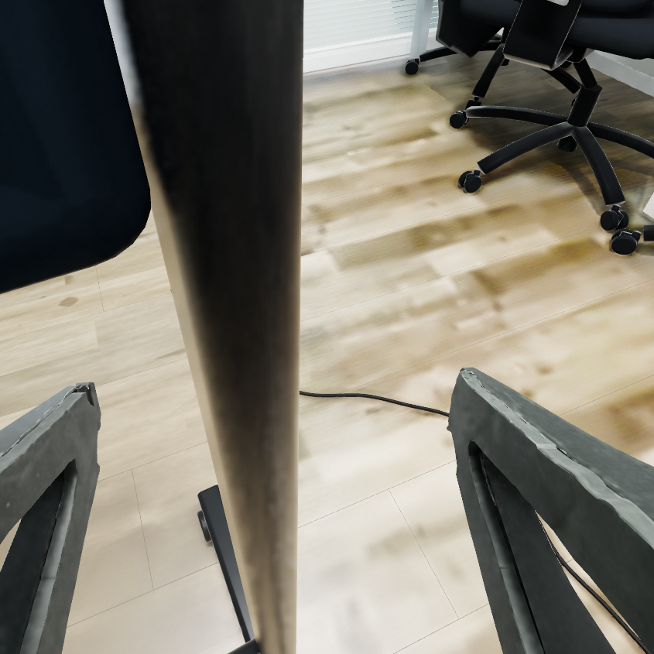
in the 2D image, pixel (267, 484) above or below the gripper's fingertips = below
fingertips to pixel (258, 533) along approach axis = 28 millimeters
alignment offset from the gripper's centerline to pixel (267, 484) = 2 millimeters to the left and 51 millimeters down
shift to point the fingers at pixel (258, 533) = 5 millimeters to the left and 87 millimeters down
